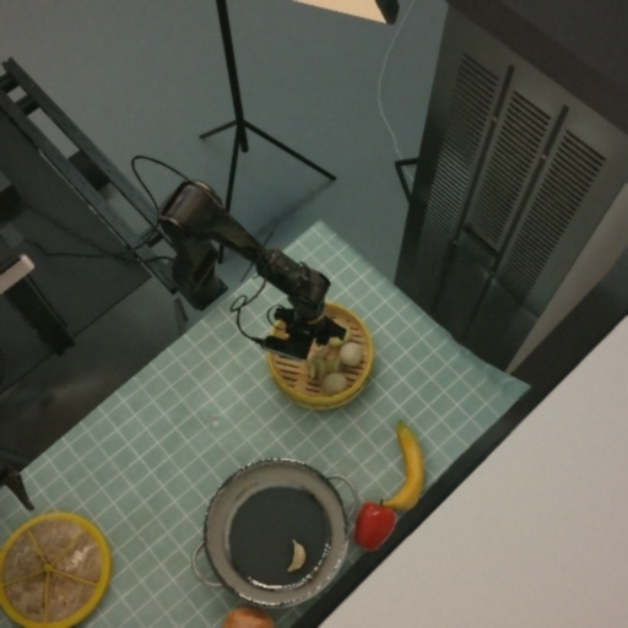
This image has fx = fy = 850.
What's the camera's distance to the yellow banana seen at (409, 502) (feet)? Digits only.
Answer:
5.5
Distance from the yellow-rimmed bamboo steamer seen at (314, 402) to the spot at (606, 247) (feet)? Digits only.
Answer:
2.7
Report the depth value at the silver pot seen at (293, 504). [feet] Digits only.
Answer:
5.6
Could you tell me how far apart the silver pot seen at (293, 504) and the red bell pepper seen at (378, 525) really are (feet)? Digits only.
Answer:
0.6
